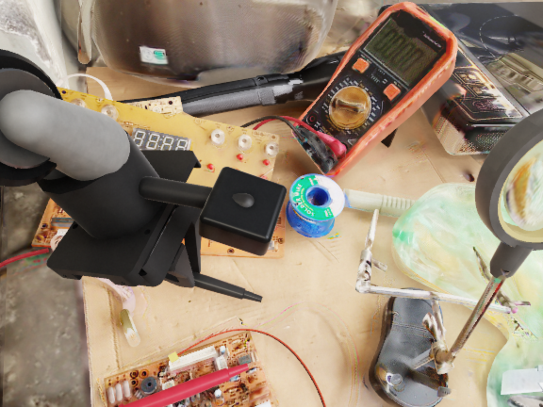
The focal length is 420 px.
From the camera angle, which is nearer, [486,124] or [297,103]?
[486,124]

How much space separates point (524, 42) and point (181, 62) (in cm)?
47.6

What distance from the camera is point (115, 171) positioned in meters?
0.240

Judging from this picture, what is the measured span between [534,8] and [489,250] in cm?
50.6

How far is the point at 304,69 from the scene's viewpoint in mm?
506

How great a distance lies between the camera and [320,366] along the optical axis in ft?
1.124

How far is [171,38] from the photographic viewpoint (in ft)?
1.432

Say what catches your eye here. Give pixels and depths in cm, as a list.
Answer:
- orange digital multimeter [343, 119]: 41.4 cm
- black multimeter probe [209, 282]: 35.1 cm
- blue solder wire spool [311, 198]: 42.1 cm
- red multimeter probe [207, 383]: 31.4 cm

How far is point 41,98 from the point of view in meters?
0.181

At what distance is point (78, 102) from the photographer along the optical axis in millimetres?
400

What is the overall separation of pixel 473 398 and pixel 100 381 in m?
0.298

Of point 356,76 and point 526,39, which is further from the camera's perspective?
point 526,39

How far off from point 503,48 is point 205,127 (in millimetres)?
427

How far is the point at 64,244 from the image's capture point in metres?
0.277

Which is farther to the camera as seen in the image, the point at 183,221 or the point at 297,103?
the point at 297,103

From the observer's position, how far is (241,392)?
1.064 feet

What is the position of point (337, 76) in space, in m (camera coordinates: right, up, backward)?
(0.068, 0.130, -0.425)

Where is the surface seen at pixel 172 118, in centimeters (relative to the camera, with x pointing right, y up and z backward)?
(-9.7, 8.4, -42.2)
